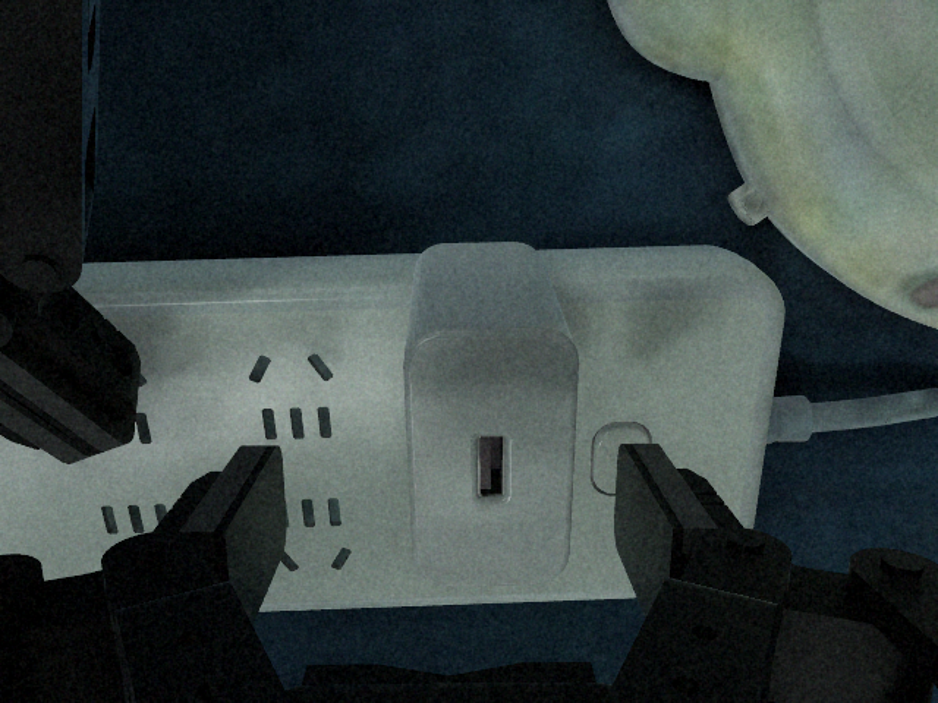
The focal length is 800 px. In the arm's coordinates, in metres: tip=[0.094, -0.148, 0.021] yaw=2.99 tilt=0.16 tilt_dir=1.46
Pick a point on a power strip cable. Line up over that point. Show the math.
Power strip cable: pixel (893, 413)
Going straight down, the gripper lands at: (449, 403)
Gap right in the image: about 0.115 m
Gap up in the image: about -0.013 m
Image right, in the arm's axes = (cos(yaw), sin(yaw)) = (cos(2.99), sin(2.99)) = (-0.989, 0.151)
Image up, in the arm's axes = (-sin(yaw), cos(yaw)) = (-0.151, -0.989)
Move = gap right * image right + gap up * image up = 0.115 * (-0.989, 0.151) + (-0.013) * (-0.151, -0.989) = (-0.112, 0.030) m
Target = tip + move = (0.094, -0.148) + (-0.112, 0.030) = (-0.018, -0.118) m
Distance to move = sqrt((-0.112)^2 + 0.030^2) = 0.116 m
Lined up to begin with (within 0.02 m)? 0.116 >= 0.02, so no
